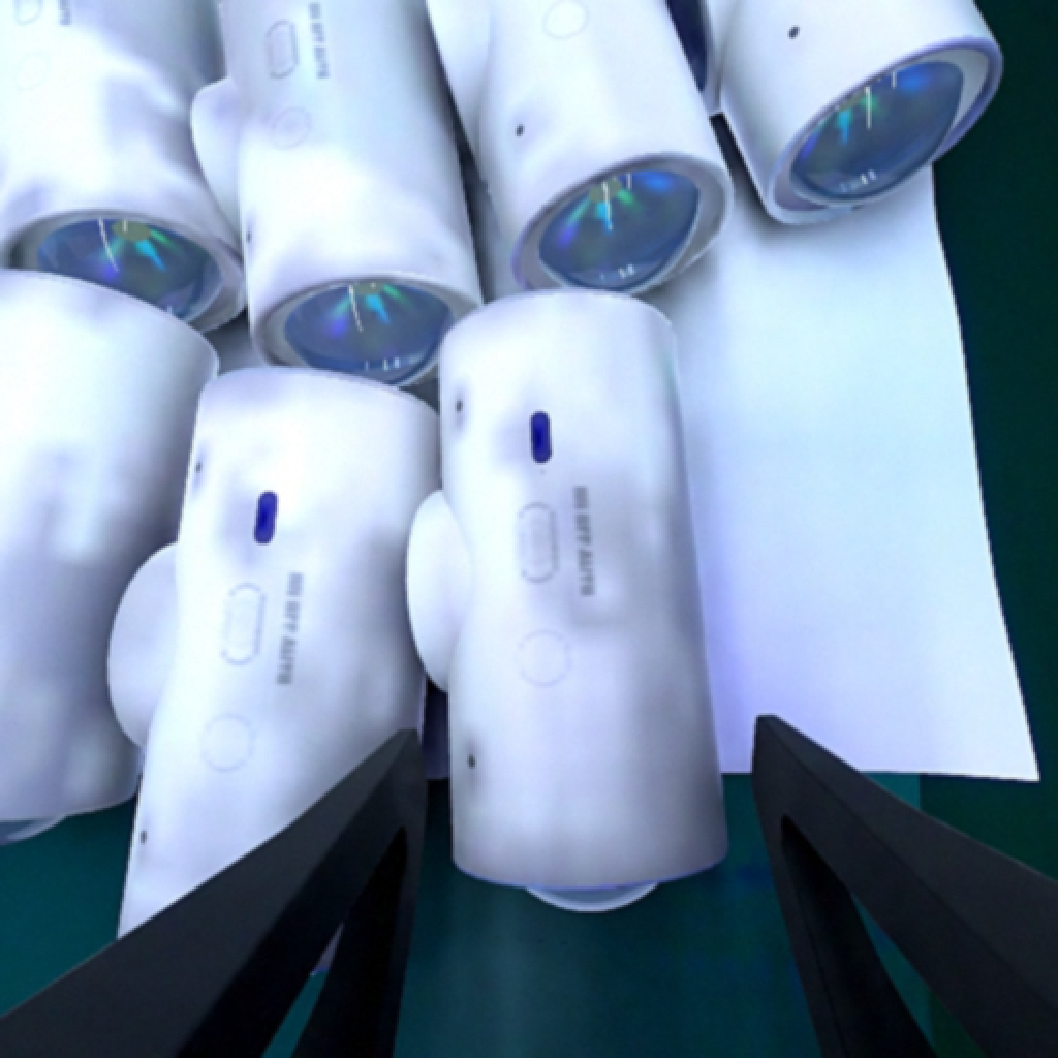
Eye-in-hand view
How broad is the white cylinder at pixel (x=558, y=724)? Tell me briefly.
The white cylinder at pixel (x=558, y=724): about 0.050 m.
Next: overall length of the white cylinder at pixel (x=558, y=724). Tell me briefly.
0.101 m.
